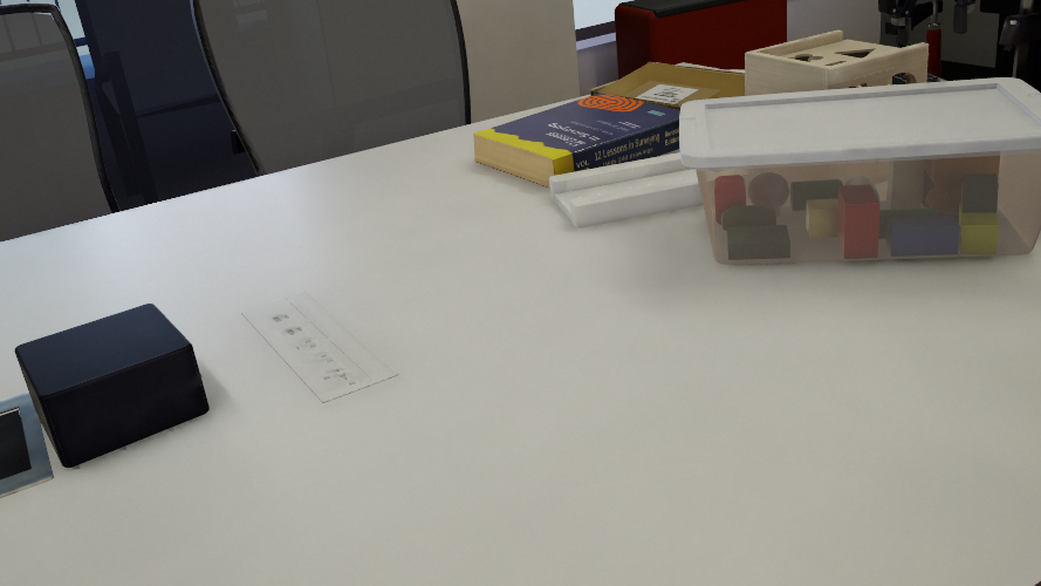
How wide must the gripper open to fit around the black box at pixel (116, 390)?
Options: 129 mm | 553 mm | 267 mm
129 mm
What is the depth value of the white tray?
Options: 5331 mm | 2442 mm | 11639 mm | 1119 mm
1119 mm
How far into the scene is the black box at pixel (116, 390), counting from the camera?
Options: 794 mm | 1652 mm | 382 mm
794 mm
Measure how far the black box at pixel (116, 390) and the white tray at pixel (639, 197) are from each other.
Options: 1072 mm | 339 mm | 1906 mm | 602 mm
602 mm
i need the depth for the lidded plastic bin at pixel (1007, 209)
Options: 894 mm | 2467 mm | 1759 mm | 1254 mm
894 mm
